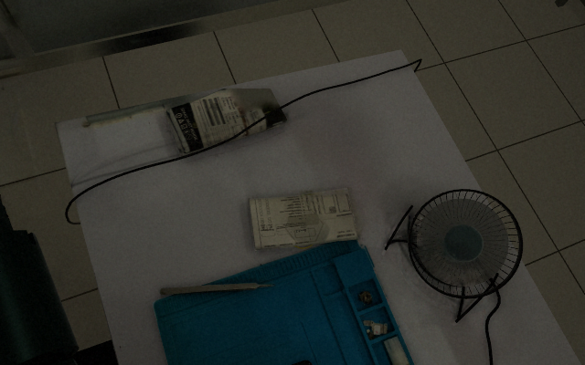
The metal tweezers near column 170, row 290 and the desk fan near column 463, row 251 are 40.2 centimetres apart.
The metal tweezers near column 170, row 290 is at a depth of 62.8 centimetres.
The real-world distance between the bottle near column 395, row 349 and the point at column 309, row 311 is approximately 12.4 centimetres.
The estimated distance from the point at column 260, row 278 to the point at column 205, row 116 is 26.0 centimetres.
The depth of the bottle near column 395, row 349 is 62.6 centimetres.
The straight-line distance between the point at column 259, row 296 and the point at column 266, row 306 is 1.7 centimetres.
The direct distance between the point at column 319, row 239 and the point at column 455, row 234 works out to 19.0 centimetres.
